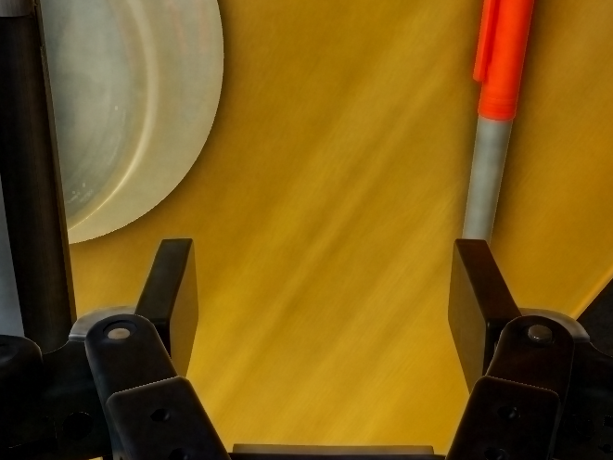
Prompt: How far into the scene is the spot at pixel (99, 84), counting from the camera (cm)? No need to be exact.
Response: 21 cm

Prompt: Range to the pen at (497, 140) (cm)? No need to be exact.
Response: 26 cm

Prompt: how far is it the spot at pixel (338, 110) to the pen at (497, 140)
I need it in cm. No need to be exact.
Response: 5 cm

